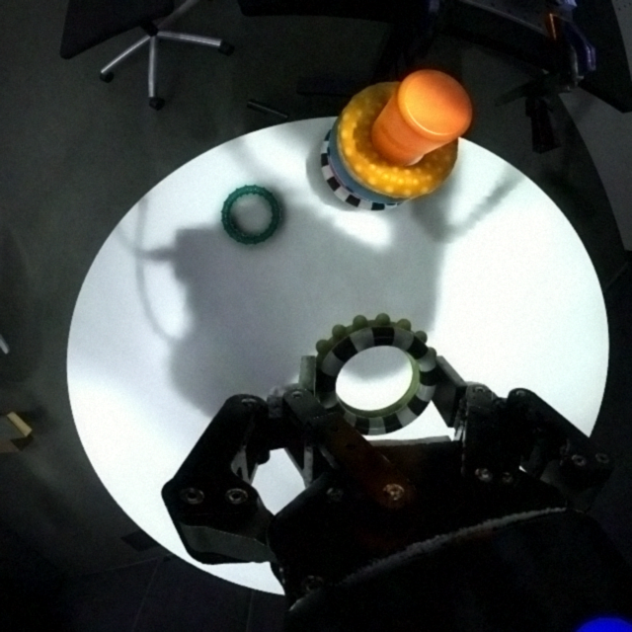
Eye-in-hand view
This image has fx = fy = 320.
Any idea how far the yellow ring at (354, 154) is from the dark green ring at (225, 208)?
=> 162 millimetres.
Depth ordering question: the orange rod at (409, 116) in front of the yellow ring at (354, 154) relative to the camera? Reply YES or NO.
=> YES.
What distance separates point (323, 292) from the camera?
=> 342 millimetres.
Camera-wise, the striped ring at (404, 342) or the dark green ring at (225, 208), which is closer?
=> The striped ring.
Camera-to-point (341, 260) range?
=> 332 millimetres.
